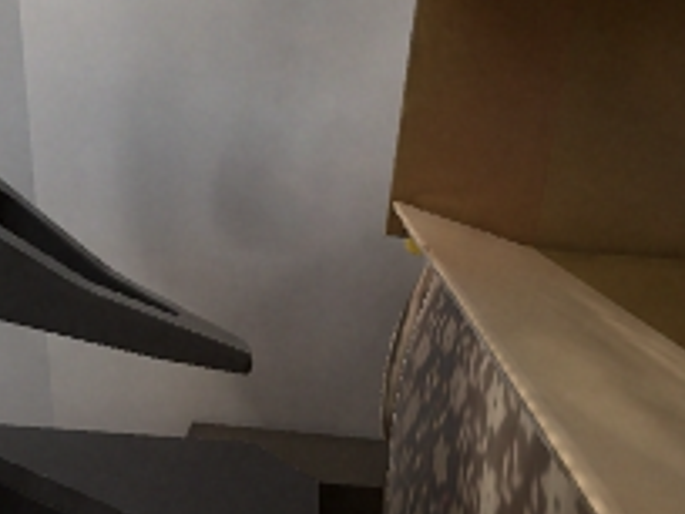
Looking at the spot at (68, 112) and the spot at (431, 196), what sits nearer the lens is the spot at (431, 196).
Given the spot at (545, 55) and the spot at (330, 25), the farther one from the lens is the spot at (330, 25).
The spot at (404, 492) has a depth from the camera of 569 millimetres.
